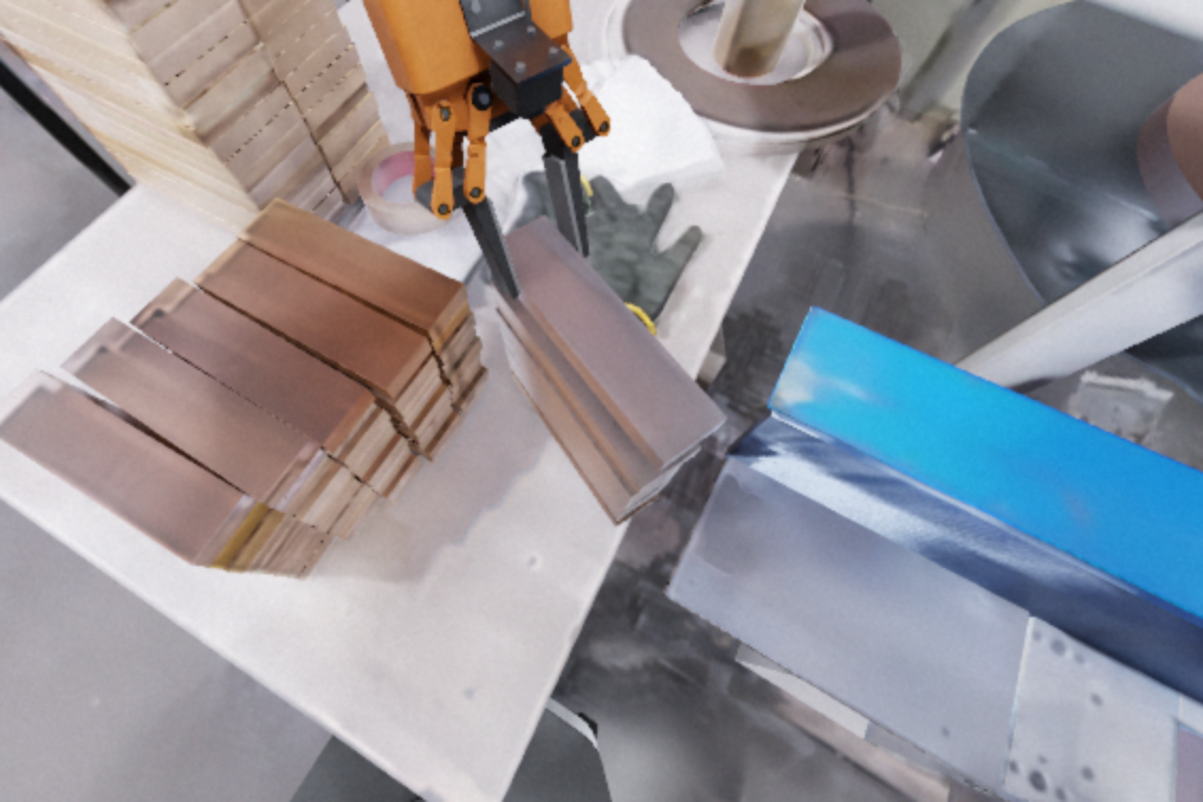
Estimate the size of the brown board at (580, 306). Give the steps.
Physical span: about 17.5 cm
Opposite edges: (518, 229), (694, 446)
Span in pixels = sqrt((694 - 518)^2 + (446 - 229)^2) = 279 px
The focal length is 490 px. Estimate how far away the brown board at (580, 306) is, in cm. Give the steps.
Depth = focal length * physical span / span in pixels = 490 * 17.5 / 279 = 30.7 cm
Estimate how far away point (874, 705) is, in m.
0.356
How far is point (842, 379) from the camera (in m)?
0.357
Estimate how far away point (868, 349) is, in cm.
36.6
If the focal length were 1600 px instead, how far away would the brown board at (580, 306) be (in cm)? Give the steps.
Depth = focal length * physical span / span in pixels = 1600 * 17.5 / 279 = 100.4 cm
